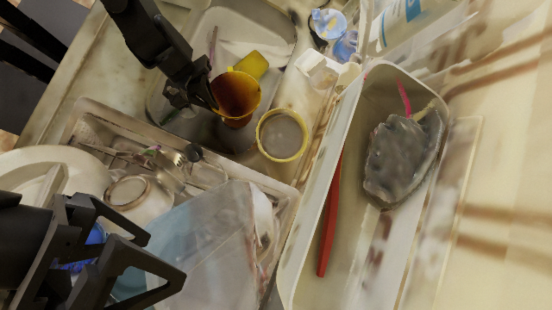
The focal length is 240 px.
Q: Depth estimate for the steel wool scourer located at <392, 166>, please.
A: It's about 0.246 m away.
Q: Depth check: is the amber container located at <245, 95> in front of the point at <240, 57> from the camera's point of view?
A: yes
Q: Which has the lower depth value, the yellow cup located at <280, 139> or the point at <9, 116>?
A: The yellow cup located at <280, 139> is in front.
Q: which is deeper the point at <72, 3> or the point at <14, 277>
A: I'd go with the point at <72, 3>.
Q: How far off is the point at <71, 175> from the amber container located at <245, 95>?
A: About 0.376 m.
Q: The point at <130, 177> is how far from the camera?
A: 0.432 m.
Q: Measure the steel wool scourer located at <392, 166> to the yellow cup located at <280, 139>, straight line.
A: Somewhere around 0.310 m.
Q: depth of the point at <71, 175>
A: That's 0.427 m.
